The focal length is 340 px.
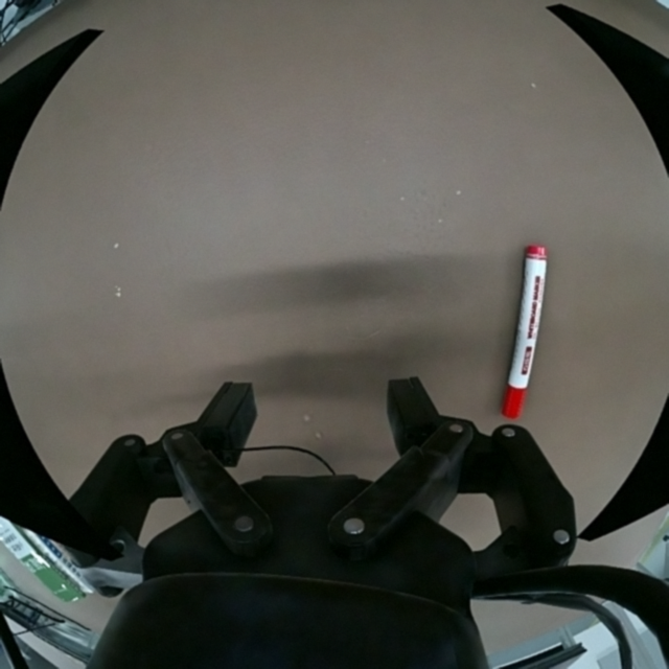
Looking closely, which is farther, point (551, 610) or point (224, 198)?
point (551, 610)

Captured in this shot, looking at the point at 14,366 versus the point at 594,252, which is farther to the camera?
the point at 14,366

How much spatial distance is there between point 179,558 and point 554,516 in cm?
9.2

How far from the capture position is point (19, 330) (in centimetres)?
24.9

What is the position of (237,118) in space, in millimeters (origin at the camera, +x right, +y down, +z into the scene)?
(-71, -158, 205)

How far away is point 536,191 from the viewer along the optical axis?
218 mm

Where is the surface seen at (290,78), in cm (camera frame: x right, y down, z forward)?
(-3.3, -18.7, 19.7)

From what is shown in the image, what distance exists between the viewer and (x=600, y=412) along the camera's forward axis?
275mm

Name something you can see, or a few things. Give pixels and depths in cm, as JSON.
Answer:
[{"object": "green book", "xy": [55, 576], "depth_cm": 31.2}, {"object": "whiteboard marker", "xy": [518, 375], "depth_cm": 24.4}]

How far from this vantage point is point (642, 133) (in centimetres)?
19.3

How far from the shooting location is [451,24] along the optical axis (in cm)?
17.9

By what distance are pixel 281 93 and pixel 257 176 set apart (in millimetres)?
67

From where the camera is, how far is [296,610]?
0.031 m

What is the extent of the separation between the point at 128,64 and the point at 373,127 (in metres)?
0.222

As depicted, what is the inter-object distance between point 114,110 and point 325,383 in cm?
29.4

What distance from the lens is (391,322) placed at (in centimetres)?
24.8

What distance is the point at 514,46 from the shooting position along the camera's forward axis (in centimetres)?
18.1

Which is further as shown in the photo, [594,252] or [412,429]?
[594,252]
